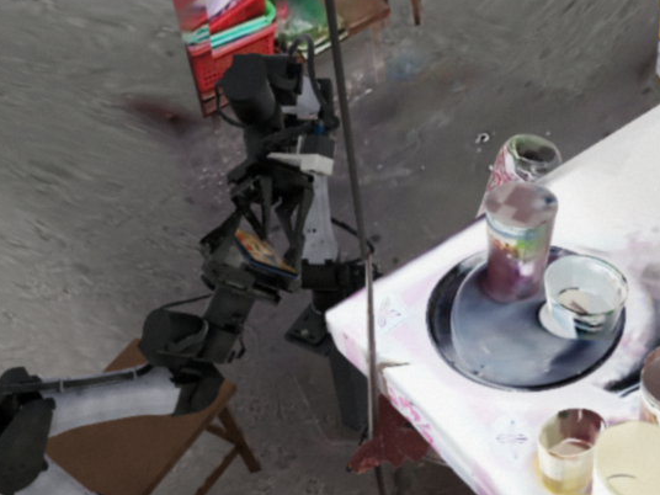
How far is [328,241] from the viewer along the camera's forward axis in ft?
5.17

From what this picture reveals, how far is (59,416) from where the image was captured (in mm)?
1099

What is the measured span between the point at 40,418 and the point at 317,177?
631 millimetres

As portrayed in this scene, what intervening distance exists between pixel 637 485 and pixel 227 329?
1.855 feet

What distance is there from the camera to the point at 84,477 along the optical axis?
5.332 feet

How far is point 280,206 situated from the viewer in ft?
3.99

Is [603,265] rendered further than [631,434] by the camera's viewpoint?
Yes

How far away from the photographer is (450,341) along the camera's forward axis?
1.22m

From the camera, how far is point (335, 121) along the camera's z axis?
1.16 meters

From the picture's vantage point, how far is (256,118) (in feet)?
3.85

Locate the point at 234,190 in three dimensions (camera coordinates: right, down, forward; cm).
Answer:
(-12.2, -7.3, 117.1)

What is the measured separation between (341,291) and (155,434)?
0.44 meters

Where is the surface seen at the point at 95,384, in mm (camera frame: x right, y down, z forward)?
(-294, 173, 1142)

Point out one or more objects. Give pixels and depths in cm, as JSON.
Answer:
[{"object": "smartphone", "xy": [251, 249], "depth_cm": 120.2}, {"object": "round tray", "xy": [495, 324], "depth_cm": 123.2}, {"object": "cream cylindrical container", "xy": [637, 463], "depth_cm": 97.3}]

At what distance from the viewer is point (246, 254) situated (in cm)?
117.1

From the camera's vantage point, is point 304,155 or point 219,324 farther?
point 219,324

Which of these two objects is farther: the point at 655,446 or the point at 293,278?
the point at 293,278

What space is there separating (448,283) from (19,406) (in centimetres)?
60.2
